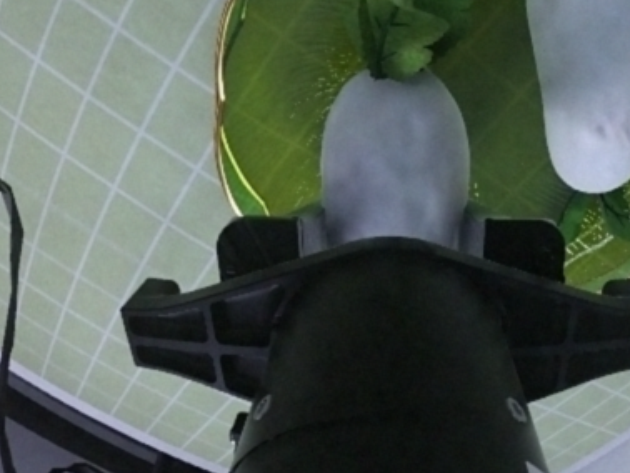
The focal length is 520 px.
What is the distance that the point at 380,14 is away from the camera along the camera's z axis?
13.6cm

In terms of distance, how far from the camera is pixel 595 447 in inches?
17.87

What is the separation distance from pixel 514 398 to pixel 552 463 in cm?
49.5

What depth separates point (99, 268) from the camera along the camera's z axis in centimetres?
35.6

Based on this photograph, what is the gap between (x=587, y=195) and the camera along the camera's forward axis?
0.247m

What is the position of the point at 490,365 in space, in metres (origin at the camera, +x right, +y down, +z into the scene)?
(0.030, 0.024, 0.086)

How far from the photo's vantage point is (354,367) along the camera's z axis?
8.1 cm

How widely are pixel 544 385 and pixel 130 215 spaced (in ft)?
0.883

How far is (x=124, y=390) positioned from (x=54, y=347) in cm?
7.4

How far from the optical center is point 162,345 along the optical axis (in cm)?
13.8

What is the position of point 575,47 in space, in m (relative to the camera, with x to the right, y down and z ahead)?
(0.097, -0.069, 0.166)

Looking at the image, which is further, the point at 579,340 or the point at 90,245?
the point at 90,245

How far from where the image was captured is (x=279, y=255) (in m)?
0.144

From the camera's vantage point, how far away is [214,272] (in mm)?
341

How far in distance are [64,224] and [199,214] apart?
4.23 inches

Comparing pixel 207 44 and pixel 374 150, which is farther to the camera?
pixel 207 44

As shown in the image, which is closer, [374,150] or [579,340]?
[579,340]

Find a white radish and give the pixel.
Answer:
[389, 154]
